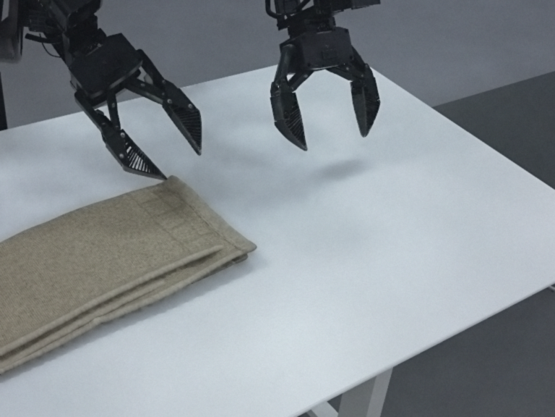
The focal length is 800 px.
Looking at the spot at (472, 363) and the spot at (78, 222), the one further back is the spot at (472, 363).
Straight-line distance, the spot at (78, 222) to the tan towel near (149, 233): 8.3 centimeters.
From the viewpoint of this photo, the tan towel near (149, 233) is 92.5 centimeters away.
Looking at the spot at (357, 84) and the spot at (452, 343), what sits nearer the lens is the spot at (357, 84).
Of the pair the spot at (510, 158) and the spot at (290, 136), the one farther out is the spot at (510, 158).
